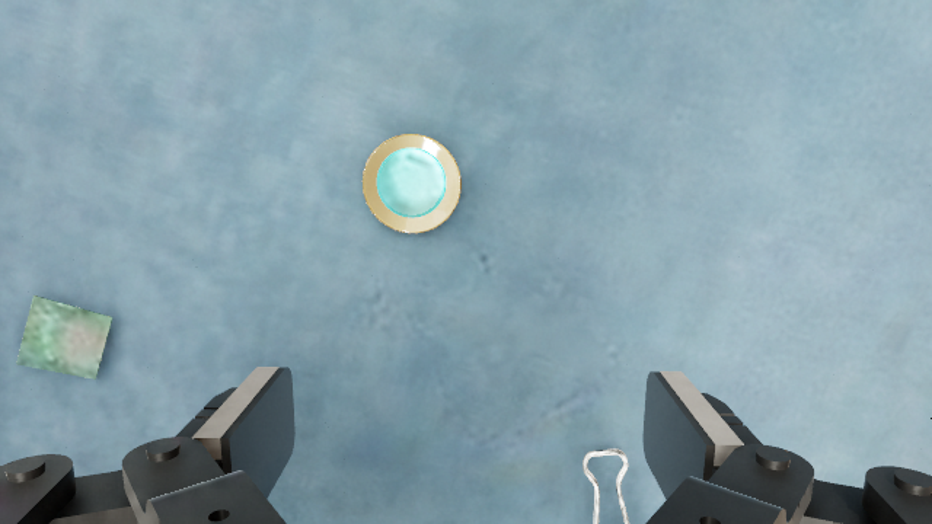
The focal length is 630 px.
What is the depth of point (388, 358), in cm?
21.2
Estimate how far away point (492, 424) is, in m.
0.216
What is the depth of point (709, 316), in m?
0.206
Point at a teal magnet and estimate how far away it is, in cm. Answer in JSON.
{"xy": [409, 184], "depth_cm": 18.6}
